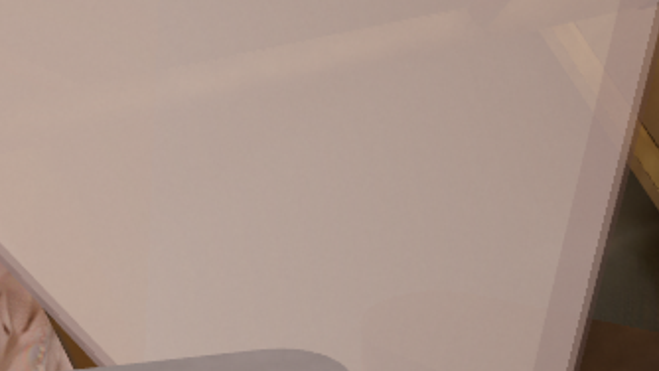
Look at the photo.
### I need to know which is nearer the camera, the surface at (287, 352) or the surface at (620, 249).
The surface at (287, 352).

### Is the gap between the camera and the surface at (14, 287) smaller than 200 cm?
Yes.

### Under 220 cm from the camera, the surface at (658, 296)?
Yes.

